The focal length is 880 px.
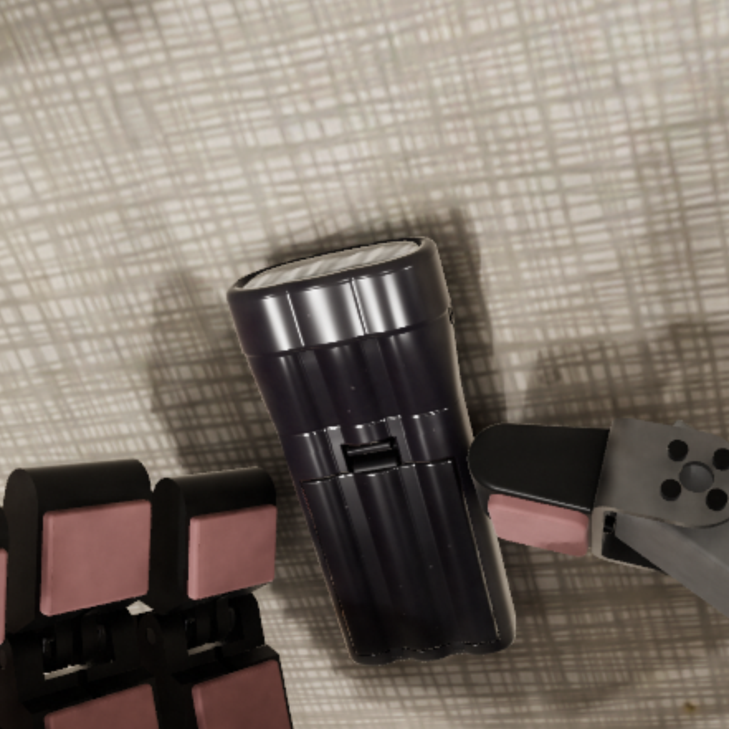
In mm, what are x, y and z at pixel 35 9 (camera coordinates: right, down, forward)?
(-73, -79, 201)

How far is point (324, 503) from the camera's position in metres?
0.208

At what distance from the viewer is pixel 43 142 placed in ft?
0.697

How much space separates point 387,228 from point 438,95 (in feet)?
0.105

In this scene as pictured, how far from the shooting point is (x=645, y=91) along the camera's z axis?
0.185 m

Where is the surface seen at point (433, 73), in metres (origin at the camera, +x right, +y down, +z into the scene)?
(0.015, -0.063, 0.191)

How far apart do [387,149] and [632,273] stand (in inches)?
2.46

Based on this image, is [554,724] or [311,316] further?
[554,724]

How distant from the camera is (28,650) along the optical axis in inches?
7.16

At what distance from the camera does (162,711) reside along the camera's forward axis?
20.2cm

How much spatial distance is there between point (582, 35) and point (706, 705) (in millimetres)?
181

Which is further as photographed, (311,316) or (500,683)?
(500,683)

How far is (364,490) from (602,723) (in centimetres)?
11.0

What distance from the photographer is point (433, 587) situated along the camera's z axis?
214mm

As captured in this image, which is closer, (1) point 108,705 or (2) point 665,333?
(1) point 108,705

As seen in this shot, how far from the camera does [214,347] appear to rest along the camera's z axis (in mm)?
226

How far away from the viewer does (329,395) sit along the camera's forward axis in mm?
198
